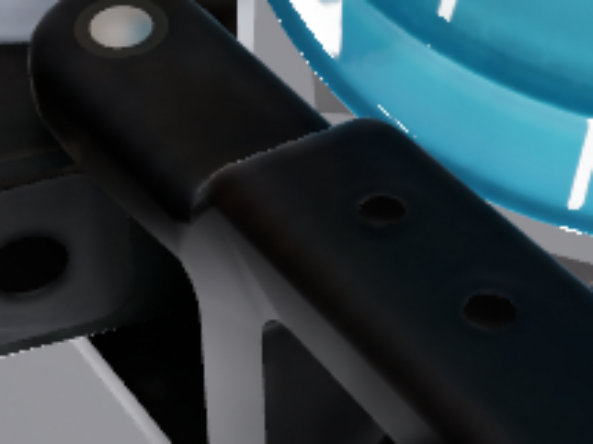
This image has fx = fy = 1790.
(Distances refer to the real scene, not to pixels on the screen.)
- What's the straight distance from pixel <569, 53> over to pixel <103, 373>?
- Roughly 3.9 cm.
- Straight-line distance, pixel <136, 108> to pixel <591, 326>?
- The distance is about 3.5 cm.
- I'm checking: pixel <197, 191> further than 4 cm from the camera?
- Yep
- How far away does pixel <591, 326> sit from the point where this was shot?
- Close to 8.5 cm.
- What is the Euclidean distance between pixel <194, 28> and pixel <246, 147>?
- Somewhere around 1.3 cm.
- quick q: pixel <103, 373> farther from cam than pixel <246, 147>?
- Yep
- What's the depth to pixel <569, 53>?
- The camera is 11.9 cm from pixel <569, 53>.
